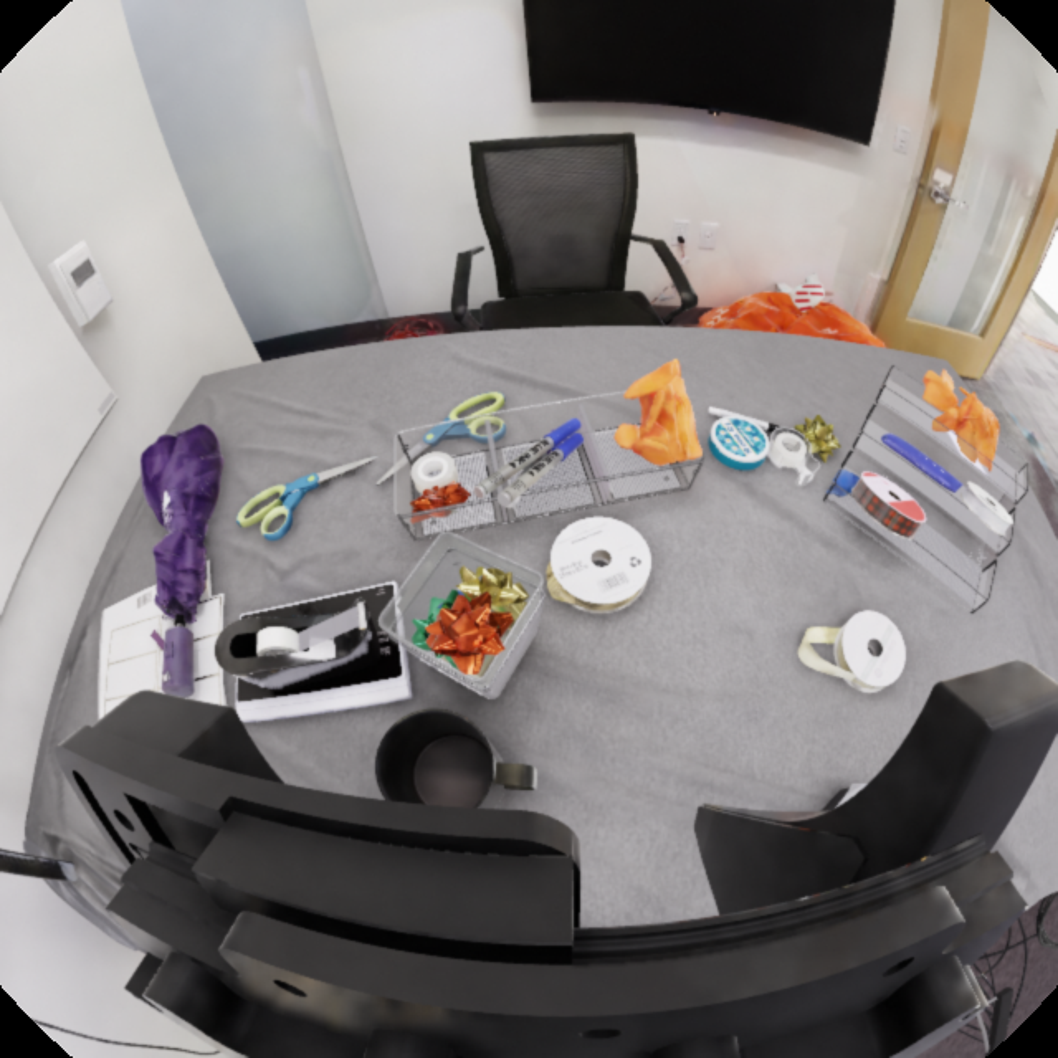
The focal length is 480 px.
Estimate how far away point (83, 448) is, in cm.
50.7
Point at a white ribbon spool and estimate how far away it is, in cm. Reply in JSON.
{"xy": [567, 579], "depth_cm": 45.7}
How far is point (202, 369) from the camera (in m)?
0.79
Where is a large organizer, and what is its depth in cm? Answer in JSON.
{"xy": [941, 549], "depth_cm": 45.0}
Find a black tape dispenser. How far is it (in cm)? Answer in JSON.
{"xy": [346, 632], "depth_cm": 39.9}
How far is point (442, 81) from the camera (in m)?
1.12
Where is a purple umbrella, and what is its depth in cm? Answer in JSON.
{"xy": [166, 468], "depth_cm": 53.0}
